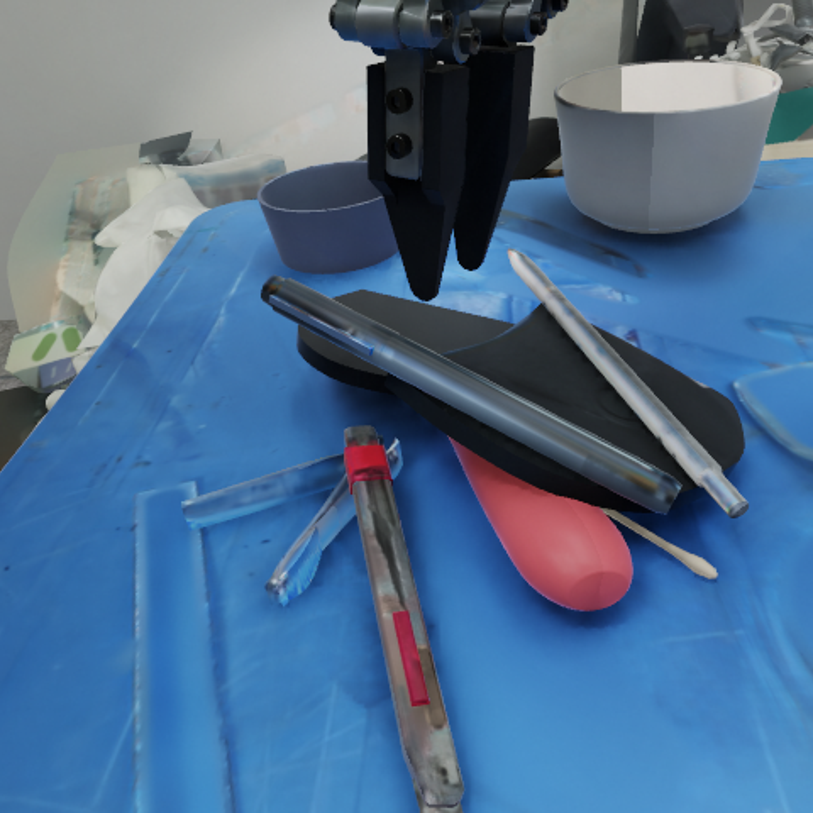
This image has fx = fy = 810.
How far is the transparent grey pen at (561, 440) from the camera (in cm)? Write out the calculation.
Real size: about 9.0 cm
Edges: (384, 348), (673, 499)
Size in pixels = sqrt((673 - 384)^2 + (499 - 348)^2) = 326 px
Depth = focal length * real size / size in pixels = 810 * 9.0 / 326 = 22.4 cm
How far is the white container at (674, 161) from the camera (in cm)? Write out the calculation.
Real size: about 9.7 cm
Edges: (561, 146), (763, 146)
Size in pixels = 763 - 561 = 202 px
Depth = focal length * real size / size in pixels = 810 * 9.7 / 202 = 38.9 cm
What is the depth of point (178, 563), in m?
0.253
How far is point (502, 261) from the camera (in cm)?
41.4
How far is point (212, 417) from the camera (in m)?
0.321
